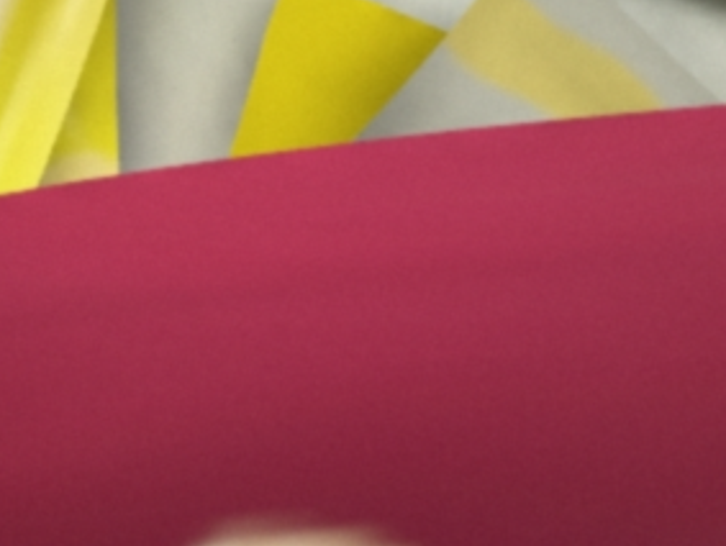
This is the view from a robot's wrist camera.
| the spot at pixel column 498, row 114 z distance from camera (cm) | 16.0 |
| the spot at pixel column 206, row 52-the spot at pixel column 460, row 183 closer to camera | spot at pixel column 460, row 183 |
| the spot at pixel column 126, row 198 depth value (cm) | 8.9 |
